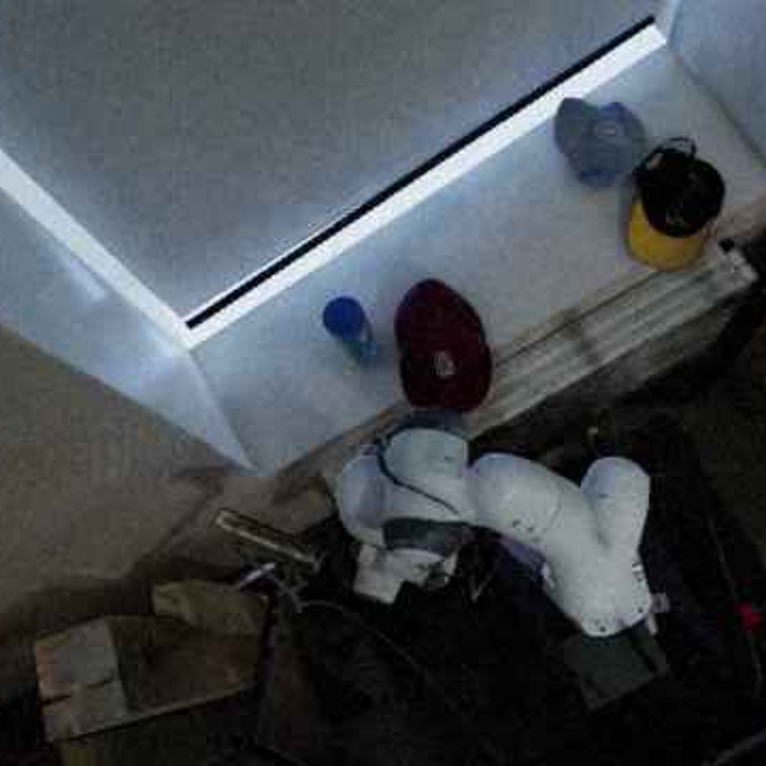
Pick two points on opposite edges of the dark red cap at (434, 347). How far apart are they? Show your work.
Physical size ≈ 17.3 cm
Edge pixels: (400, 352), (484, 340)
Size in the image = √((484 - 400)² + (352 - 340)²) = 85 px
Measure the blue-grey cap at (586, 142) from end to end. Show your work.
Physical size ≈ 19.7 cm
Edge pixels: (553, 138), (646, 150)
Size in the image = √((646 - 553)² + (150 - 138)²) = 94 px
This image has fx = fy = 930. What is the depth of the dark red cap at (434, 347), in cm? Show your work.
Distance from the camera = focal length · physical size / size in the image = 930 · 17.3 / 85 = 189.3 cm
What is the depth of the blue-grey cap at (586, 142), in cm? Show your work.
Distance from the camera = focal length · physical size / size in the image = 930 · 19.7 / 94 = 194.9 cm
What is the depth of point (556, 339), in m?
2.087
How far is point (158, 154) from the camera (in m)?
1.450
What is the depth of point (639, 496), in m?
1.420
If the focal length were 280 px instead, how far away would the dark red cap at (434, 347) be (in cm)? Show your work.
Distance from the camera = focal length · physical size / size in the image = 280 · 17.3 / 85 = 57.0 cm
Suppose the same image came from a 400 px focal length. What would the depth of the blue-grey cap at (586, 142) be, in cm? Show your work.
Distance from the camera = focal length · physical size / size in the image = 400 · 19.7 / 94 = 83.8 cm
